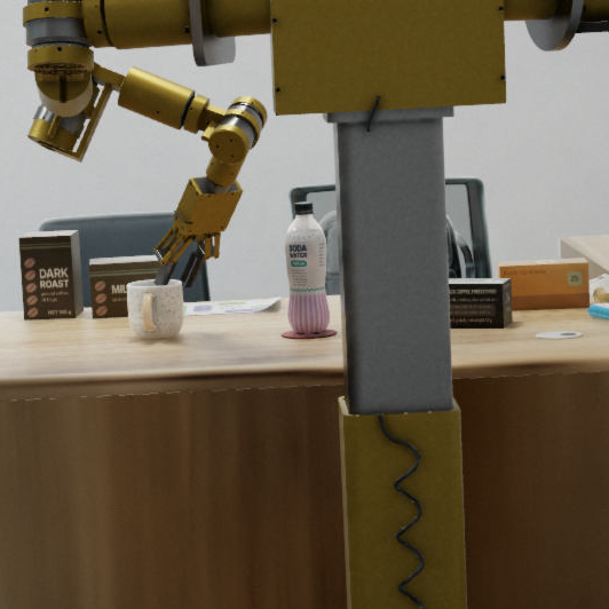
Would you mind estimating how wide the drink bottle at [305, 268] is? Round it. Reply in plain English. Somewhere near 6 centimeters.
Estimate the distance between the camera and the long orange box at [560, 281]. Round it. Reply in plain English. Roughly 355 centimeters from the viewpoint.
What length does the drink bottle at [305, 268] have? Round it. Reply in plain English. Probably 20 centimeters.
